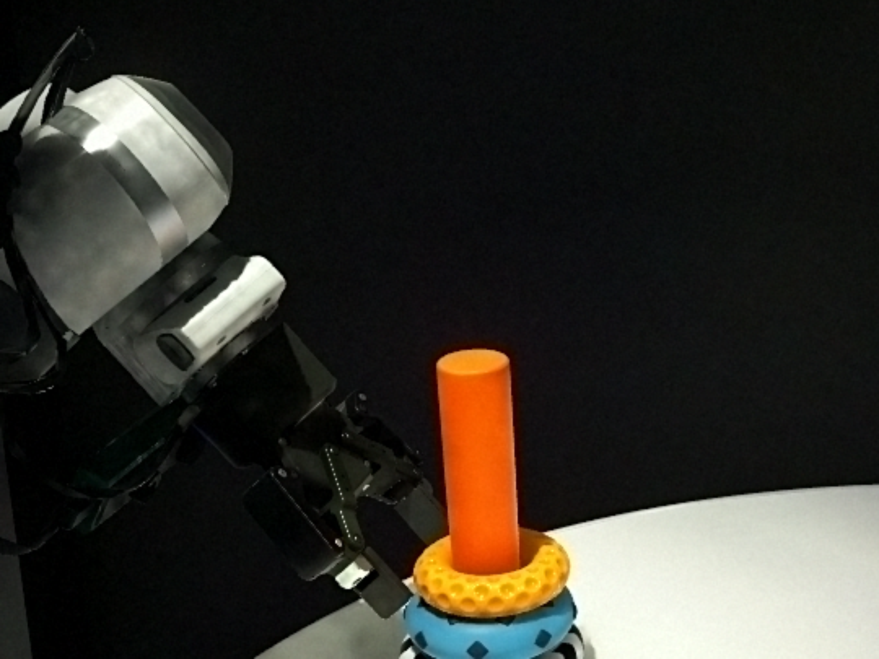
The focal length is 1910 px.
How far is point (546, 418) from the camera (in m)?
2.101
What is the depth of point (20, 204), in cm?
93.0
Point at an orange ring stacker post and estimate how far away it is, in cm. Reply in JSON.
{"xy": [489, 490], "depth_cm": 105.3}
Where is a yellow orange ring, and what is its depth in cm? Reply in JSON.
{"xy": [433, 563], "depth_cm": 107.7}
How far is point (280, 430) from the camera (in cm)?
104.7
